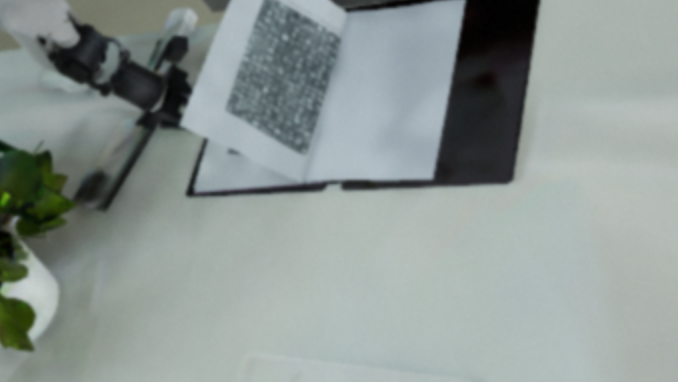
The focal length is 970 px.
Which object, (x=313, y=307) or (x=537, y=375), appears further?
(x=313, y=307)

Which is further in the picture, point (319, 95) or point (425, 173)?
point (319, 95)

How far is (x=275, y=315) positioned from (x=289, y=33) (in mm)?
400

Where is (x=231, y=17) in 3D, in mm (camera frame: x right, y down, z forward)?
(-147, -237, 1304)

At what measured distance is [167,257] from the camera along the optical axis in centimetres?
134.7

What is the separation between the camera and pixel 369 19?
140.4cm

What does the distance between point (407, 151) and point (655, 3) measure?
35.3 centimetres

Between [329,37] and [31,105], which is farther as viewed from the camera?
[31,105]

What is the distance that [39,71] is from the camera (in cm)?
174.7

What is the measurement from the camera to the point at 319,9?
1.39 metres

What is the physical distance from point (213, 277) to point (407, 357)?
0.32 meters

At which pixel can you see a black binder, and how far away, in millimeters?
(363, 83), 1344 millimeters

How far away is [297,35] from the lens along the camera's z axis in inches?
53.28

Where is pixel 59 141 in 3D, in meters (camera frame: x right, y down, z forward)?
(-0.472, -0.084, 1.605)

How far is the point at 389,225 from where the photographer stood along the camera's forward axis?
1.20 meters

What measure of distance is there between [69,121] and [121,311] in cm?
43.5

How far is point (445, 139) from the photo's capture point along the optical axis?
1230 millimetres

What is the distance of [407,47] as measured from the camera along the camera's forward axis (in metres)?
1.34
